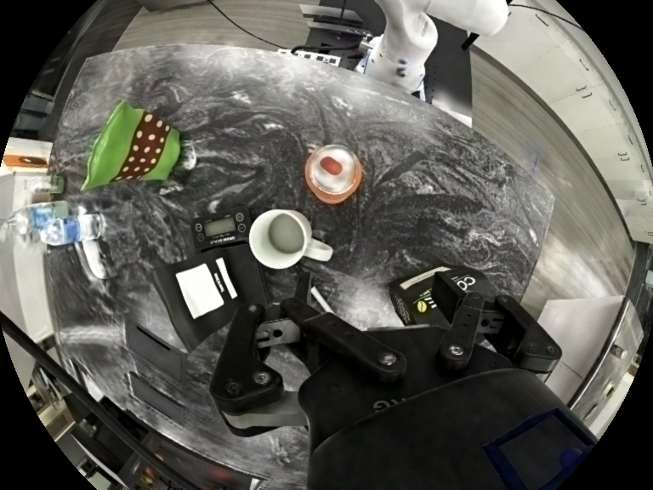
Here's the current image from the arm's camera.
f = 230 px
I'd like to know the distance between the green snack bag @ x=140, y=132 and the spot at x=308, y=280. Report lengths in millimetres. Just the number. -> 386
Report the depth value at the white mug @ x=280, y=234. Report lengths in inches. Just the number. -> 15.6
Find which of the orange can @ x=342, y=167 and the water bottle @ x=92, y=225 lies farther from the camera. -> water bottle
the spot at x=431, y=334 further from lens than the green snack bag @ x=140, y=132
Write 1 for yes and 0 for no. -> 0
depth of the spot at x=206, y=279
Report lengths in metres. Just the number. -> 0.330
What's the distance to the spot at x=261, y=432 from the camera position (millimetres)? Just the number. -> 63
